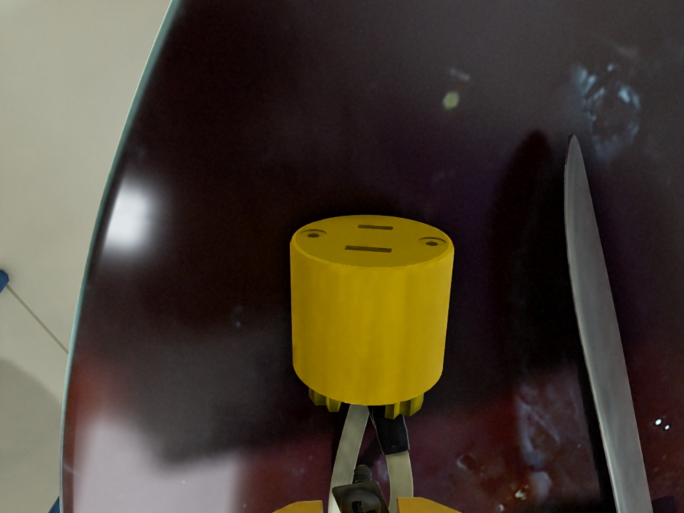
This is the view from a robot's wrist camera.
### How far forward along the gripper's pointing direction does the large knife sit relative to the gripper's fingertips? Reply in plain English.
Counting only the direction the gripper points, the large knife is ahead of the jaw tips by 4.3cm.

### How far forward along the gripper's pointing direction does the yellow electrical connector sit relative to the gripper's fingertips? Reply in plain English.
Counting only the direction the gripper points, the yellow electrical connector is ahead of the jaw tips by 1.5cm.

### to point at the yellow electrical connector how must the gripper move in left right and up down
Reply in plain English.
To point right at the yellow electrical connector, I need to shift 0.4cm right and 2.4cm up.

### Give the vertical distance between the gripper's pointing direction and the large knife in the hand-mounted camera view. Reply in plain English.
Seen from the wrist camera, the large knife sits off the gripper axis vertically, at 0.9cm up.

### how much do we shift the wrist sideways to center the fingers on the large knife
Reply in plain English.
I need to move sideways to line up with the large knife, and the move is 5.6cm right.

